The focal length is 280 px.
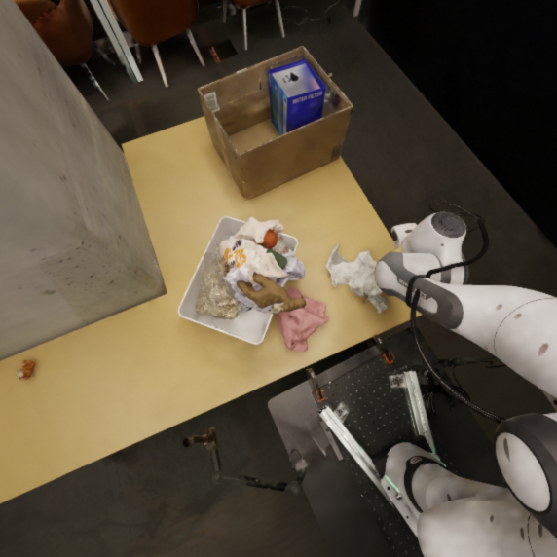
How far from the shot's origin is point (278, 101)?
1.11 m

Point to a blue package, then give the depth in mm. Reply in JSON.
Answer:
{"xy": [296, 80], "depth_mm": 1072}

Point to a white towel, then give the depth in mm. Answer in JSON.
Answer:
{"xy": [360, 279], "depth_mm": 1001}

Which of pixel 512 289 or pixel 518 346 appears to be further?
pixel 512 289

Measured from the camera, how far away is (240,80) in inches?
42.29

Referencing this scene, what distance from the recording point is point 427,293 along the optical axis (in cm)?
48.8

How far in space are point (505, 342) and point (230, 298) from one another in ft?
2.39

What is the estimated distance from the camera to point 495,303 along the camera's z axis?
40.5 cm

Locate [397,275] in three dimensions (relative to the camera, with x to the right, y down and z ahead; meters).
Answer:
(0.239, -0.009, 0.570)

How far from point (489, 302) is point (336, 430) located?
25.57 inches

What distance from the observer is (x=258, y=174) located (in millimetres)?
1064

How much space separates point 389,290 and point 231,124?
1056 millimetres

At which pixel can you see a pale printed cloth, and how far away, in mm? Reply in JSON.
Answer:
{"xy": [267, 265], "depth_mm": 876}

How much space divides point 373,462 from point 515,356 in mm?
646

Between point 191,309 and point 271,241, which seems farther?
point 191,309

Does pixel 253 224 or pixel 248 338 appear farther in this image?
pixel 248 338

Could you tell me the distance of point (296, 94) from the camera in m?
1.06

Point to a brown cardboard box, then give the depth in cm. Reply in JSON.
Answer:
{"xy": [275, 157], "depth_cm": 102.6}

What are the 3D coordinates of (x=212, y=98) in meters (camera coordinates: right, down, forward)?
(-0.266, -0.719, 1.082)

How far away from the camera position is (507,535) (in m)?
0.40

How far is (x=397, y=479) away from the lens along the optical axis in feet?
2.47
